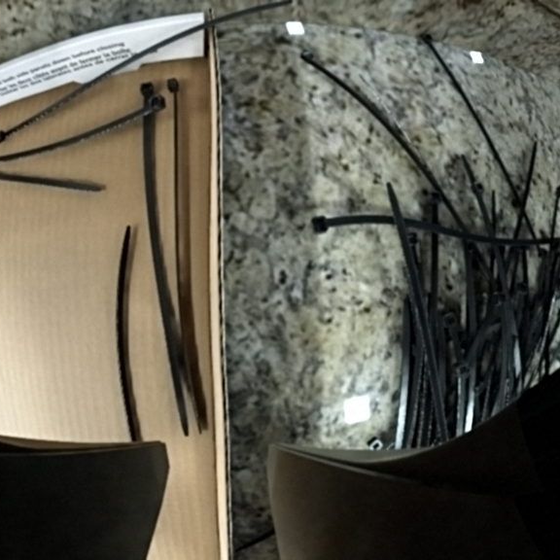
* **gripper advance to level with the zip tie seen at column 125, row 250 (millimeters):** 90
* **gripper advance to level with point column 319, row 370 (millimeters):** 77
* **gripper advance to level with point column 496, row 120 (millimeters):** 122
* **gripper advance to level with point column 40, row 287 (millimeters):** 89
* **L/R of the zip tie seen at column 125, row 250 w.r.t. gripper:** left
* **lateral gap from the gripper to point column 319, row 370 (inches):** 2.0 to the right
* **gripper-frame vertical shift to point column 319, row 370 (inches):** 0.8 down
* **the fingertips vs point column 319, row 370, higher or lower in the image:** lower
